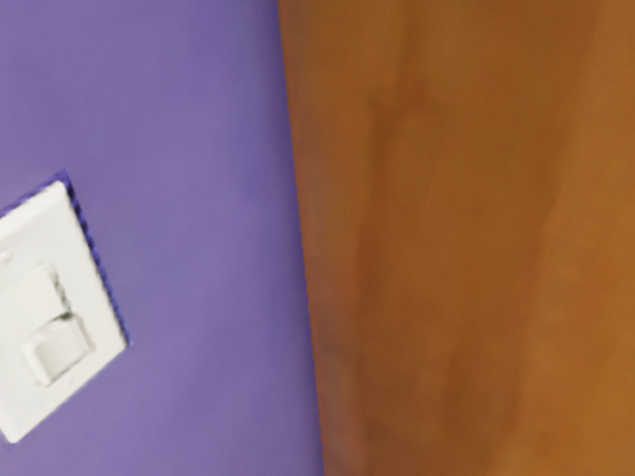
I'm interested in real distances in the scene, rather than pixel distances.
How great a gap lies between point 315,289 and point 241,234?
103mm

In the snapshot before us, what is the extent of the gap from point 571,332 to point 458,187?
103mm

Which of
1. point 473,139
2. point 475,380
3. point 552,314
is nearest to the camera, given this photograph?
point 473,139

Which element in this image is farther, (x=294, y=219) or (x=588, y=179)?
(x=294, y=219)

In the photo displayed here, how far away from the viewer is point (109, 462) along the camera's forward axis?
48.1cm

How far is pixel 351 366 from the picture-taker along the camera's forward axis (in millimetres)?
609

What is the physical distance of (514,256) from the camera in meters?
0.41

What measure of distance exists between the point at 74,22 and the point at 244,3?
0.344 ft

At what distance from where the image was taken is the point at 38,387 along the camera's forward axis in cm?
39.1

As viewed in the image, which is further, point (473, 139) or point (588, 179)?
point (473, 139)

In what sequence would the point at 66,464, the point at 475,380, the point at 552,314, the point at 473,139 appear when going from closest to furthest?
the point at 473,139
the point at 552,314
the point at 66,464
the point at 475,380

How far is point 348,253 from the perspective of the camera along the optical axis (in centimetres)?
51.6

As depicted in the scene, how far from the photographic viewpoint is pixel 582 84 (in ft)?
1.06

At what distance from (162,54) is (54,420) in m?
0.21

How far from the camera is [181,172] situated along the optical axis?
41.9 centimetres

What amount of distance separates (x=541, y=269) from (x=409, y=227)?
8.6cm

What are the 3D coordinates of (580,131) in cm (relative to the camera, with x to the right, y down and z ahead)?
(11.6, -4.7, 33.7)

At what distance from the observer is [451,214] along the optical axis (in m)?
0.42

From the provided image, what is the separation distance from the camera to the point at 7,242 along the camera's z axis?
0.34 metres

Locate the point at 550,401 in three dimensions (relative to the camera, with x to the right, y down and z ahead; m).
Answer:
(0.144, 0.101, 0.467)

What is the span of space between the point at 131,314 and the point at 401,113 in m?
0.19

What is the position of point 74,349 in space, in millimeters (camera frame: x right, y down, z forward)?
(-123, 57, 390)

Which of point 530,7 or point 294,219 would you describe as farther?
point 294,219
